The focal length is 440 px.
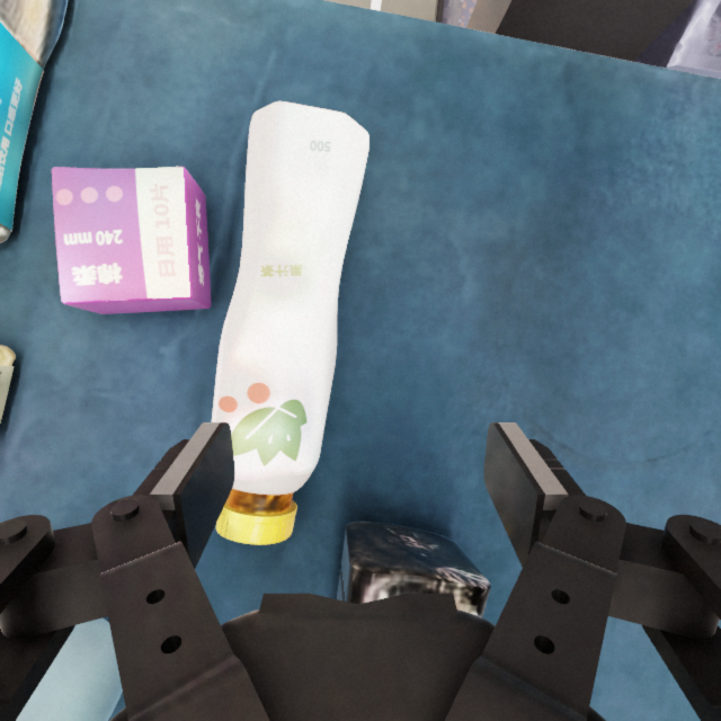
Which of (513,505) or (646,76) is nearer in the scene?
(513,505)

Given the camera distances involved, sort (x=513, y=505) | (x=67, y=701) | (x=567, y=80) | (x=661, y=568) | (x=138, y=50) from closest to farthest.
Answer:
(x=661, y=568) → (x=513, y=505) → (x=67, y=701) → (x=138, y=50) → (x=567, y=80)

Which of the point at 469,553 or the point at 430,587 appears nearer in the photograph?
the point at 430,587

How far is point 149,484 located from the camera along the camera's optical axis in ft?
0.345

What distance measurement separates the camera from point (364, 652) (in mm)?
61

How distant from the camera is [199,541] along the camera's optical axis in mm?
107

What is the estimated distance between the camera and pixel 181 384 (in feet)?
0.858

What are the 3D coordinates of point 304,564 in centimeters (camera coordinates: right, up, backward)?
(-3.4, -12.3, -26.5)

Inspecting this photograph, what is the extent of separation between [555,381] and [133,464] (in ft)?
0.864

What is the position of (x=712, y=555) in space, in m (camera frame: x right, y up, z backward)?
(0.062, -0.034, -0.077)

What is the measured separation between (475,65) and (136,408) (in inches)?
11.82

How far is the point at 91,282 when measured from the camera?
0.722 feet

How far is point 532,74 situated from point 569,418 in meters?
0.223

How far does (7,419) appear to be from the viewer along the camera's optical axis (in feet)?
0.830

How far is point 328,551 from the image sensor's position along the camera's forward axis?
26.6cm

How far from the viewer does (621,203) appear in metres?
0.288

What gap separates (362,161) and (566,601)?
0.210m

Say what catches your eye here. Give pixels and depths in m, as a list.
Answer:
- small purple pack (109, 234): 0.220 m
- white bottle (293, 142): 0.209 m
